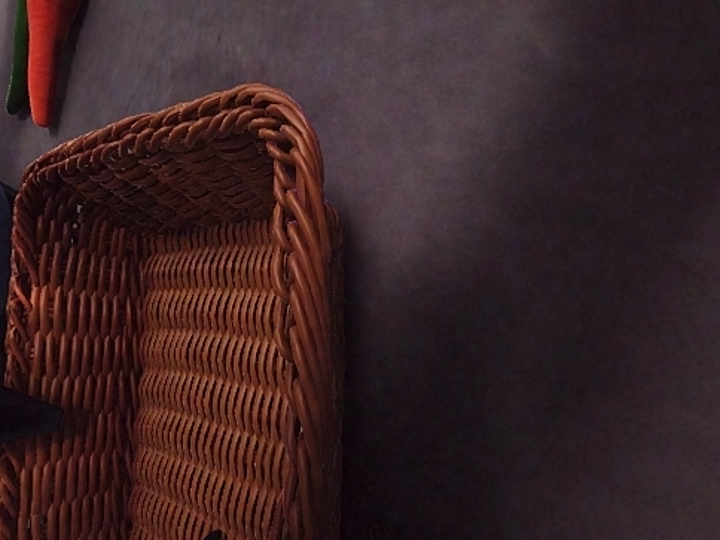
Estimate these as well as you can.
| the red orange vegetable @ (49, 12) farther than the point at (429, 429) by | 5.1 in |
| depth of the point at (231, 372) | 6.9 in |
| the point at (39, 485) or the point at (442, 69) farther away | the point at (39, 485) |
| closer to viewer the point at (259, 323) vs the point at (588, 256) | the point at (588, 256) |
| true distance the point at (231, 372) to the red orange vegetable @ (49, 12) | 13.3 in |
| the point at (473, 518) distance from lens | 5.4 in |
